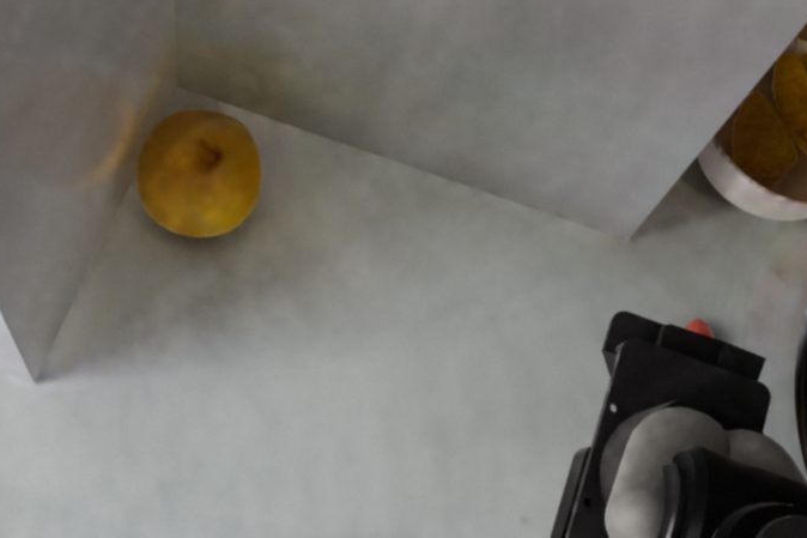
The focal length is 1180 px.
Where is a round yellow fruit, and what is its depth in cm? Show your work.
Location: (199, 183)
Edges: (198, 109), (198, 237)
Apparent size = 237 − 109 = 128 px
Actual size ≈ 7.8 cm
Distance from the camera = focal length × actual size ÷ apparent size = 1180 × 7.8 ÷ 128 = 71.9 cm
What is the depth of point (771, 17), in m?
0.555
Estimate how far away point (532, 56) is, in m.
0.643
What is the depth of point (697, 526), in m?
0.358
